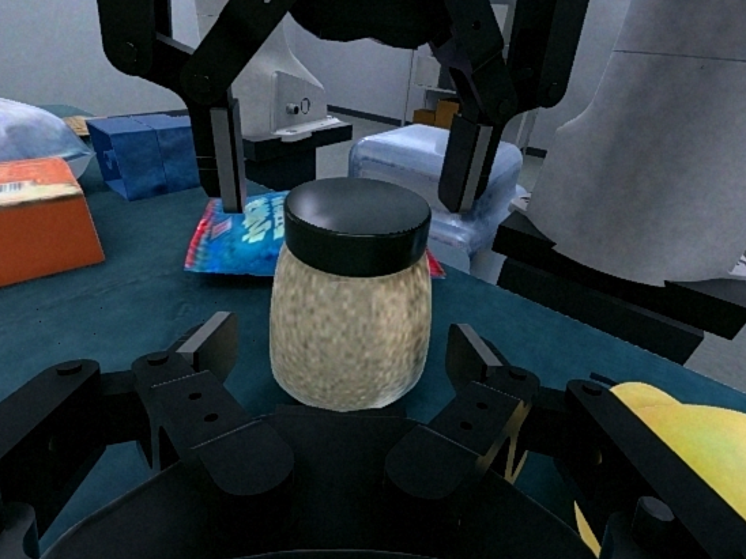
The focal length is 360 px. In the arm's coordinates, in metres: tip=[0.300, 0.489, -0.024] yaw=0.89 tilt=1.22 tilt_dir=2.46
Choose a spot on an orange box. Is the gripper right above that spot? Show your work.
Orange box: pixel (41, 221)
Spot straight below the gripper: (340, 401)
Gap right in the picture ≈ -0.191 m
Gap up in the picture ≈ 0.094 m
Picture right, in the arm's axes = (cos(yaw), sin(yaw)) = (cos(0.89), sin(0.89)) = (0.629, 0.777)
Picture up, in the arm's axes = (-sin(yaw), cos(yaw)) = (-0.777, 0.629)
Move = gap right * picture right + gap up * picture up = -0.191 * (0.629, 0.777) + 0.094 * (-0.777, 0.629) = (-0.193, -0.089) m
Goal = tip + move = (0.300, 0.489) + (-0.193, -0.089) = (0.107, 0.400) m
Length of the move = sqrt((-0.193)^2 + (-0.089)^2) = 0.213 m
Lined up (within 0.02 m)? 0.213 >= 0.02, so no
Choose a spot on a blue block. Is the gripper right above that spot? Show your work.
Blue block: pixel (119, 148)
Spot straight below the gripper: (340, 401)
Gap right in the picture ≈ -0.208 m
Gap up in the picture ≈ 0.215 m
Picture right, in the arm's axes = (cos(yaw), sin(yaw)) = (cos(0.89), sin(0.89)) = (0.629, 0.777)
Picture up, in the arm's axes = (-sin(yaw), cos(yaw)) = (-0.777, 0.629)
Move = gap right * picture right + gap up * picture up = -0.208 * (0.629, 0.777) + 0.215 * (-0.777, 0.629) = (-0.298, -0.026) m
Goal = tip + move = (0.300, 0.489) + (-0.298, -0.026) = (0.002, 0.463) m
Length of the move = sqrt((-0.298)^2 + (-0.026)^2) = 0.299 m
Lined up (within 0.02 m)? 0.299 >= 0.02, so no
